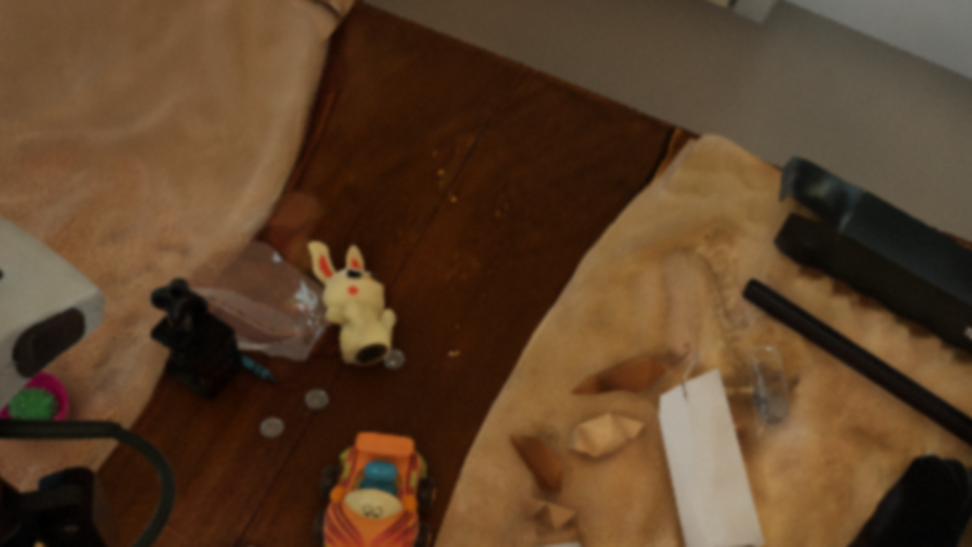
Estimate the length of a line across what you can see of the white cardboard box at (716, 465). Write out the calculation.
Real size ≈ 6.8 cm
Edges: (672, 476), (742, 459)
Size in pixels = √((742 − 672)² + (476 − 459)²) = 72 px
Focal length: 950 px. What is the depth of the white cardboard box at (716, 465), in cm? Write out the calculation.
Depth = focal length × real size / size in pixels = 950 × 6.8 / 72 = 89.7 cm
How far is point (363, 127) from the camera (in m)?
1.057
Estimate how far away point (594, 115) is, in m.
1.124
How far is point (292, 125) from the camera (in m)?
1.026
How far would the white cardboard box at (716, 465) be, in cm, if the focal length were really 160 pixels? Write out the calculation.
Depth = focal length × real size / size in pixels = 160 × 6.8 / 72 = 15.1 cm
